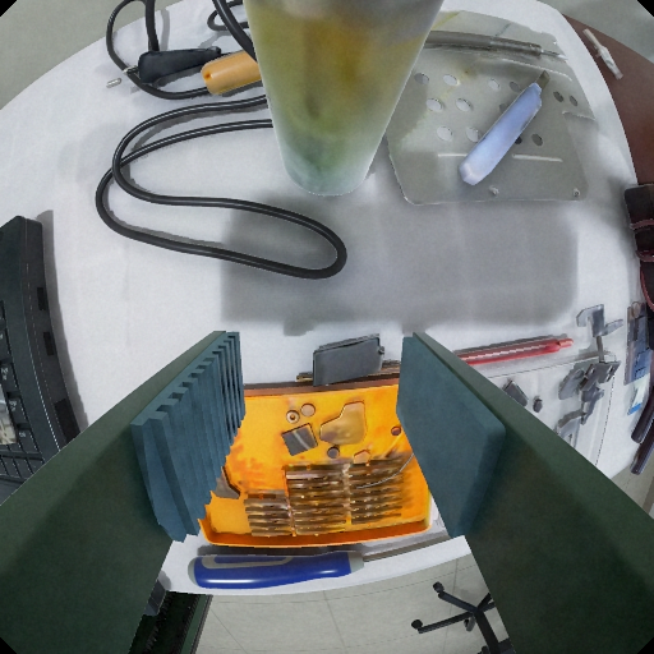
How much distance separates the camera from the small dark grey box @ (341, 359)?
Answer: About 0.129 meters
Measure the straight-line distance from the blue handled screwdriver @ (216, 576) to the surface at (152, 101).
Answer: About 0.264 meters
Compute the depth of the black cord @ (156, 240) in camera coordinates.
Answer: About 0.117 meters
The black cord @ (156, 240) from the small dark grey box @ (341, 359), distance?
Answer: About 0.096 meters
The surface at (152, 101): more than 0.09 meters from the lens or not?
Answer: Yep
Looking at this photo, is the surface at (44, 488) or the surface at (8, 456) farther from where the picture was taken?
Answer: The surface at (8, 456)
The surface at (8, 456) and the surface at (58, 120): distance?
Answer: About 0.220 meters
